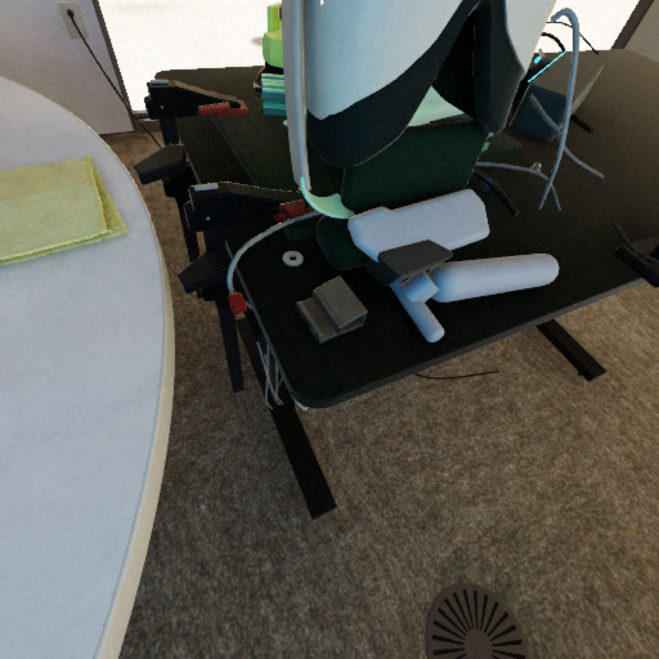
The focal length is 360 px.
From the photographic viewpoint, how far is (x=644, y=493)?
99.2 cm

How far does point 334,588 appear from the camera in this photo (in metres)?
0.793

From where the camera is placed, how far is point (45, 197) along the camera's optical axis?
358mm

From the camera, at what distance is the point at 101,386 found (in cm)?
26.2

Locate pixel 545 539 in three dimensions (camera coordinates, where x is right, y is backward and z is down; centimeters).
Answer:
(53.9, -89.6, 52.6)

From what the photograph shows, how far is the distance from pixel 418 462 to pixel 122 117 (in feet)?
6.755

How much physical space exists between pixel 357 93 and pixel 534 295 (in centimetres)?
24.6

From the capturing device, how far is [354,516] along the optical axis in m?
0.883

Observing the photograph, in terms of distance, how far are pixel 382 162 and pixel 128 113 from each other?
6.730ft

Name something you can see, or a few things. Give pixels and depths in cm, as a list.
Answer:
- yellow towel [48, 222]: 34.1 cm
- cord [232, 268]: 30.3 cm

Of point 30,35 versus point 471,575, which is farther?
point 30,35

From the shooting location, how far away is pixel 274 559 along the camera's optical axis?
815 millimetres

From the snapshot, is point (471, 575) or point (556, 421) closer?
point (471, 575)

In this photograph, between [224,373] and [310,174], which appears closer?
[310,174]

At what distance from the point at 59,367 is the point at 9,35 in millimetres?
1959

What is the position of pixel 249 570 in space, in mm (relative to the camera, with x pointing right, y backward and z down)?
(-179, -797, 536)

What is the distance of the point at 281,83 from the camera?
474 millimetres

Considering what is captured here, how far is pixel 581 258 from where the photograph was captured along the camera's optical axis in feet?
1.255
